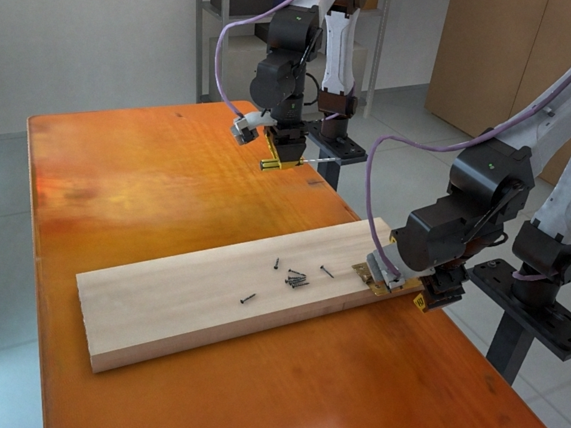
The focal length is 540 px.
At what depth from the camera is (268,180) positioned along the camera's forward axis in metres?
1.174

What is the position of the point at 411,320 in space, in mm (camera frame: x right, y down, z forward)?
(197, 167, 855)

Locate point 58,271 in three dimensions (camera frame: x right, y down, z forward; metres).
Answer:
(-0.369, 0.093, 0.866)

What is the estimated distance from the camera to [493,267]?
3.124 ft

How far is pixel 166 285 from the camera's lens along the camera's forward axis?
81.4cm

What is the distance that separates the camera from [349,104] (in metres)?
1.244

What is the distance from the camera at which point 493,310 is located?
201.9 centimetres

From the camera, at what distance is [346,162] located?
49.75 inches

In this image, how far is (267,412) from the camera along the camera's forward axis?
0.693 metres

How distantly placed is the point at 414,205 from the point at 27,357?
5.833ft

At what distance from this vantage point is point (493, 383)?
770mm

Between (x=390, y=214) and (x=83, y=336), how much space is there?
1936 mm

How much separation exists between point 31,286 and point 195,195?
3.756 ft

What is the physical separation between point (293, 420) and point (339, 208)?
0.508 m

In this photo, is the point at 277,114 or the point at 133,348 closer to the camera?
the point at 133,348

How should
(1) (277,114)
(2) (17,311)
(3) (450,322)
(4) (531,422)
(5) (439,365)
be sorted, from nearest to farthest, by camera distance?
(4) (531,422) → (5) (439,365) → (3) (450,322) → (1) (277,114) → (2) (17,311)

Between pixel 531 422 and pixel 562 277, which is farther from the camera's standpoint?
pixel 562 277
